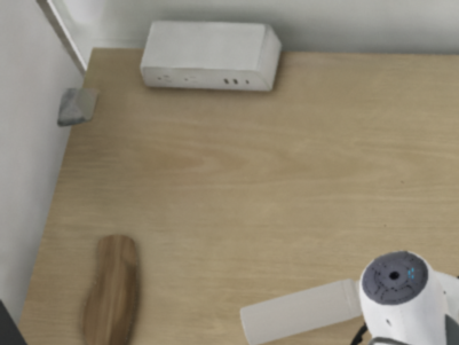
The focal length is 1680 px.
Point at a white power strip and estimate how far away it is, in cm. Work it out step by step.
Pixel: (259, 52)
Endpoints: (144, 52), (279, 57)
Size in the image = sqrt((279 - 144)^2 + (57 - 52)^2) = 135 px
Physical size ≈ 18.8 cm
Depth = focal length * physical size / size in the image = 1680 * 18.8 / 135 = 234.0 cm
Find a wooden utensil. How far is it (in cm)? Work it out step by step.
Pixel: (117, 265)
Endpoints: (81, 318), (129, 329)
Size in the image = sqrt((129 - 81)^2 + (329 - 318)^2) = 49 px
Physical size ≈ 6.8 cm
Depth = focal length * physical size / size in the image = 1680 * 6.8 / 49 = 233.1 cm
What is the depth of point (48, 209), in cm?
235.8
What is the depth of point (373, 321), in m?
1.720
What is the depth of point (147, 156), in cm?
233.4
